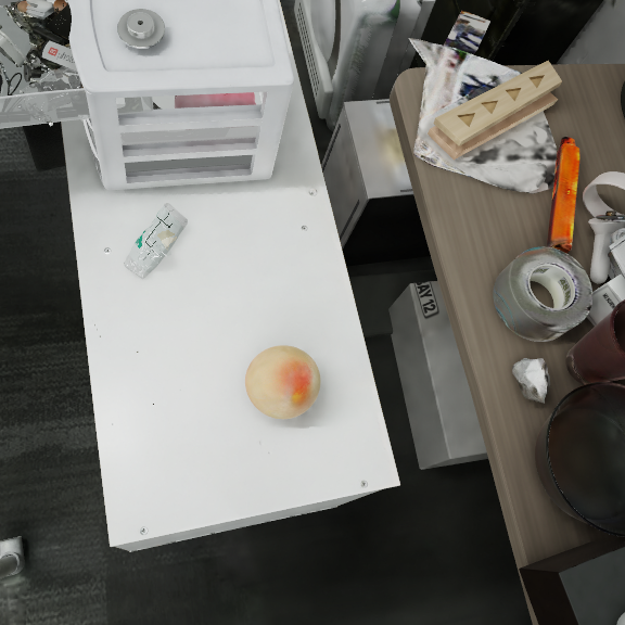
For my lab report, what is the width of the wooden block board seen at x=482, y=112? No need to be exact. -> Measured across, the wooden block board seen at x=482, y=112 comes to 0.07 m.
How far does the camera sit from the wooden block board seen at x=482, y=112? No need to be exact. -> Seen from the camera, the wooden block board seen at x=482, y=112 lies at a depth of 0.93 m.
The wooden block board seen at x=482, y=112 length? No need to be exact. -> The real-world length of the wooden block board seen at x=482, y=112 comes to approximately 0.21 m.
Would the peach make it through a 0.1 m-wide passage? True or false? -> true
